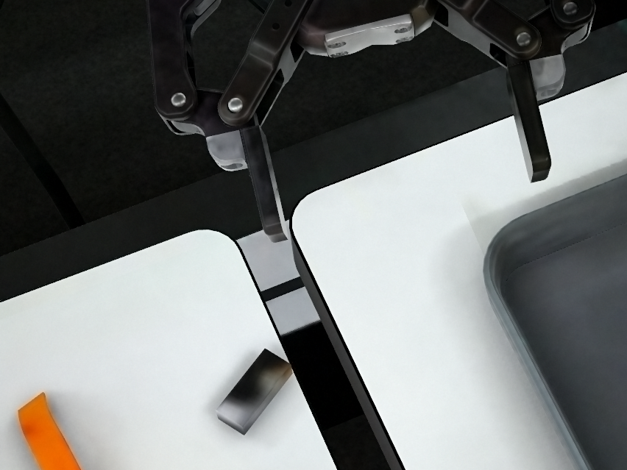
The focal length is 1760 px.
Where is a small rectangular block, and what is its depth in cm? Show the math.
Pixel: (254, 395)
Edge pixels: (228, 425), (281, 357)
Span in pixels = sqrt((281 - 228)**2 + (425 - 357)**2) = 86 px
Real span ~ 3.3 cm
Depth = focal length * real span / span in pixels = 1760 * 3.3 / 86 = 67.5 cm
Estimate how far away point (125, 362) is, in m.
0.700
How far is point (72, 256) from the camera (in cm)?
90.4
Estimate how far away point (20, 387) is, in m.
0.696
